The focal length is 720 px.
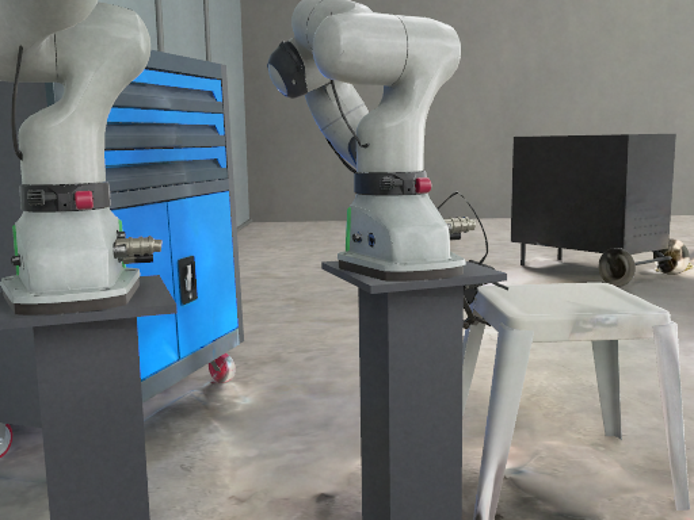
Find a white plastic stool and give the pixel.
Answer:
[549,313]

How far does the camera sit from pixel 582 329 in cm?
141.6

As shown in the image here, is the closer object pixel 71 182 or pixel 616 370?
pixel 71 182

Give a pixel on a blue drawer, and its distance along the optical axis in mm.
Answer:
[197,130], 2061 mm

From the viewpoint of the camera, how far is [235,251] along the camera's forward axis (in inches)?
89.56

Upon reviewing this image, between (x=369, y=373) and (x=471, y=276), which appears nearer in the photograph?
(x=471, y=276)

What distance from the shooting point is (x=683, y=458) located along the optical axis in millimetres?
1464

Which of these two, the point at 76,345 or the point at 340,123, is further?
the point at 340,123

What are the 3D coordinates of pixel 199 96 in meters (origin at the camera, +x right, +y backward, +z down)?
(-0.424, -2.071, -0.471)

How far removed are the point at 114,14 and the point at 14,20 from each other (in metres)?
0.145

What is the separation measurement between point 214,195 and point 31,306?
1.277 m

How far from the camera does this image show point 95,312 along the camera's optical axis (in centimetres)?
90.6

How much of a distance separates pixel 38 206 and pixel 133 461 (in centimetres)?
37.2

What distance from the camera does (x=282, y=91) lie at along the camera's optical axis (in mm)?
1427

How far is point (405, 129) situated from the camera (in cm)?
112.4

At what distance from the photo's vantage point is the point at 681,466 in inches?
57.67

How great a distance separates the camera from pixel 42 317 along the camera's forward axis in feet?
2.907

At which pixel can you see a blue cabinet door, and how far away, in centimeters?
(198, 249), 205.6 centimeters

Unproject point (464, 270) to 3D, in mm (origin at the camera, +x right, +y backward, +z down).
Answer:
(186, -1142, 16)

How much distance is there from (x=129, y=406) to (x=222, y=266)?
122.6cm
